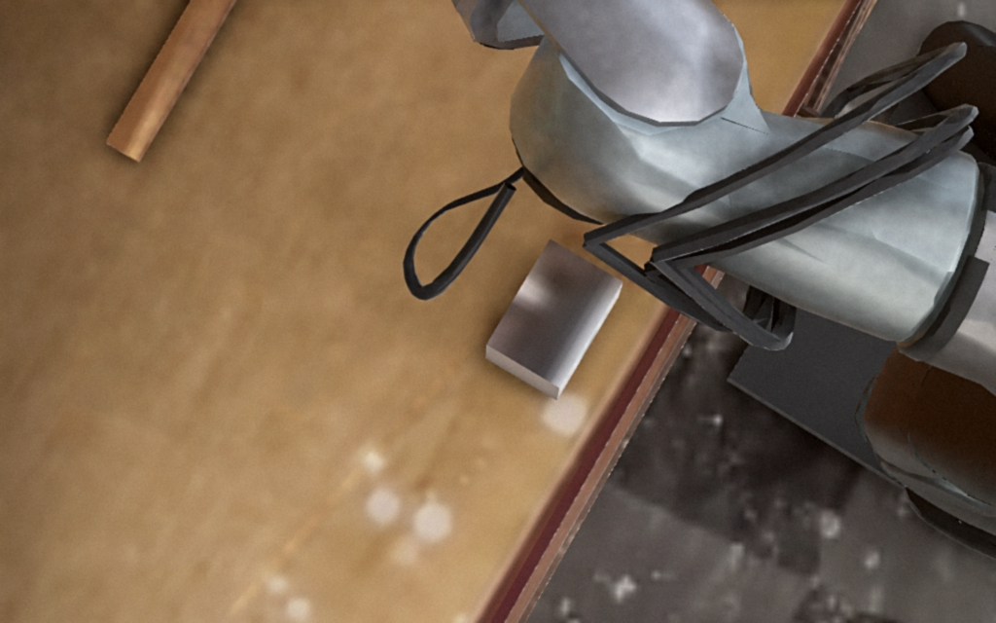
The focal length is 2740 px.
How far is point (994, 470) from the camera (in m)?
1.32
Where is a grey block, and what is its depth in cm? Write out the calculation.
Position in the image: (560, 313)
Edges: (518, 377), (588, 261)
Size in the image = √((588 − 518)² + (377 − 261)²) = 135 px
True size ≈ 5.9 cm
Distance = focal length × true size ÷ size in the image = 2740 × 5.9 ÷ 135 = 119.7 cm
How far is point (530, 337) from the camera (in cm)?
112.4
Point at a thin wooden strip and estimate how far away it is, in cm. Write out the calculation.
Position in the image: (179, 61)
Edges: (153, 61), (187, 81)
Size in the image = √((187 − 153)² + (81 − 61)²) = 39 px
True size ≈ 1.7 cm
Distance = focal length × true size ÷ size in the image = 2740 × 1.7 ÷ 39 = 119.4 cm
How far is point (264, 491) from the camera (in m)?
1.16
